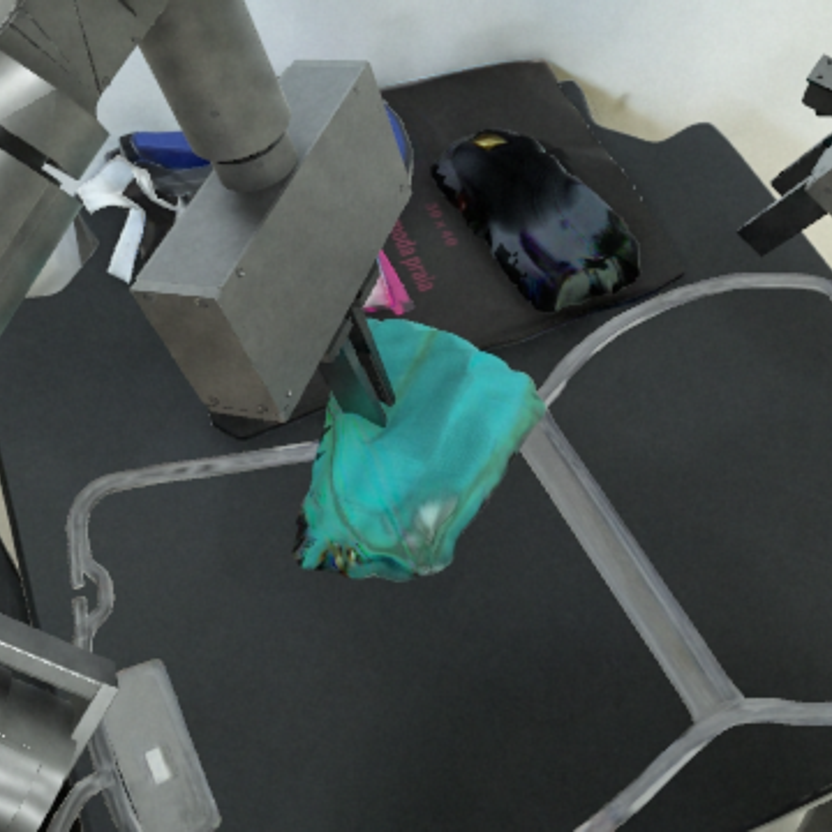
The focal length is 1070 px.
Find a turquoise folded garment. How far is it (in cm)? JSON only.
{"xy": [449, 410], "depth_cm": 62.9}
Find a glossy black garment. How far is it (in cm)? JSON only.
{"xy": [537, 204], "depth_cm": 90.8}
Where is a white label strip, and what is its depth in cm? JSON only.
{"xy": [121, 264], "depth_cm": 85.8}
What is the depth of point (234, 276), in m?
0.447
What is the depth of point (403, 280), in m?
0.877
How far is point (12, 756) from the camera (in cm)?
36.6
